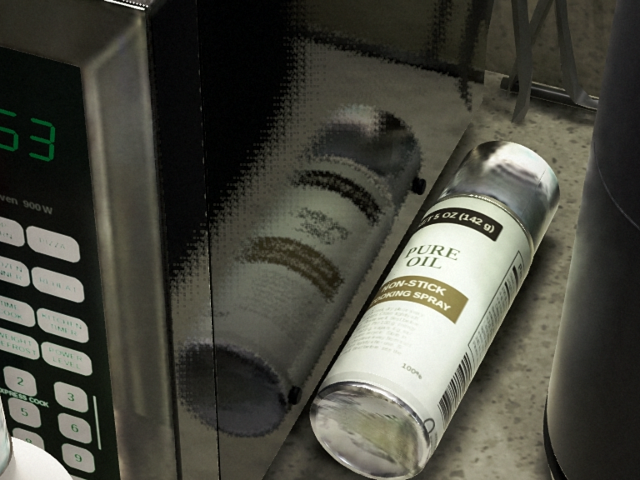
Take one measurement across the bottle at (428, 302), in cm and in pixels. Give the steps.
Physical size ≈ 5.1 cm
Edges: (386, 277), (492, 340)
Size in pixels = √((492 - 386)² + (340 - 277)²) = 123 px
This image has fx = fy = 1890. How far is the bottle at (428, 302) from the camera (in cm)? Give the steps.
Distance from the camera = focal length · physical size / size in pixels = 1890 · 5.1 / 123 = 78.4 cm
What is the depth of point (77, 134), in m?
0.545
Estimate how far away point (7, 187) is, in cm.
57.0
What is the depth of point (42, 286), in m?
0.593
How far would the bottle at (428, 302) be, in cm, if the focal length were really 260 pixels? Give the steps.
Distance from the camera = focal length · physical size / size in pixels = 260 · 5.1 / 123 = 10.8 cm
